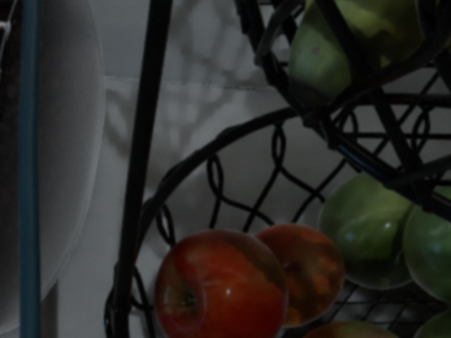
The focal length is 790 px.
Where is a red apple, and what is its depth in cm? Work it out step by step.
Pixel: (239, 298)
Endpoints: (153, 297), (288, 297)
Span in the image = 288 - 153 = 135 px
Actual span ~ 6.5 cm
Distance from the camera = focal length * actual span / span in the image = 790 * 6.5 / 135 = 38.0 cm
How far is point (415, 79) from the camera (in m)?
0.585
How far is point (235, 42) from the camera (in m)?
0.583
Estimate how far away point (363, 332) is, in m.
0.378
